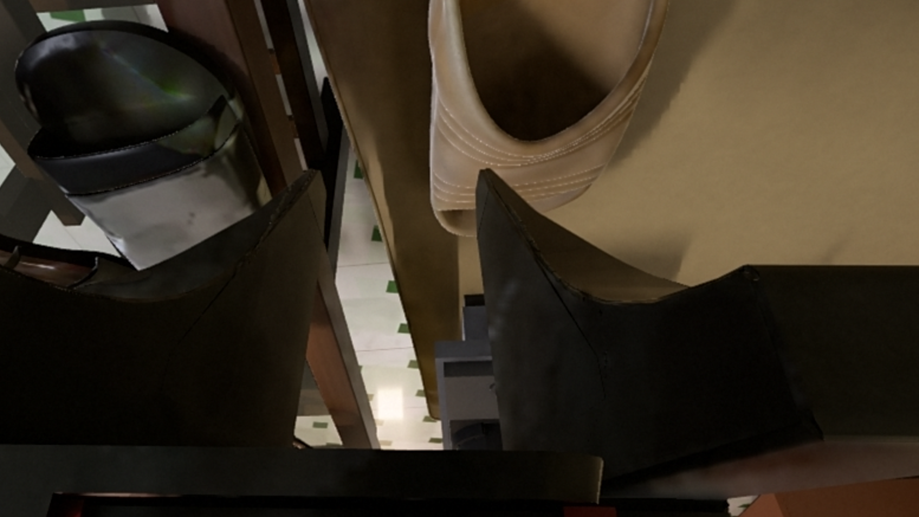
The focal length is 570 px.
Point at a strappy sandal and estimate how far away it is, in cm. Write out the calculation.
Position in the image: (85, 94)
Opposite edges: (47, 175), (231, 82)
Size in pixels = sqrt((231 - 47)^2 + (175 - 82)^2) = 206 px
True size: about 8.5 cm
Depth = focal length * true size / size in pixels = 570 * 8.5 / 206 = 23.5 cm
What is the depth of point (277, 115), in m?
0.257
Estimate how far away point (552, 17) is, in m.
0.272
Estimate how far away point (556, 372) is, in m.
0.079
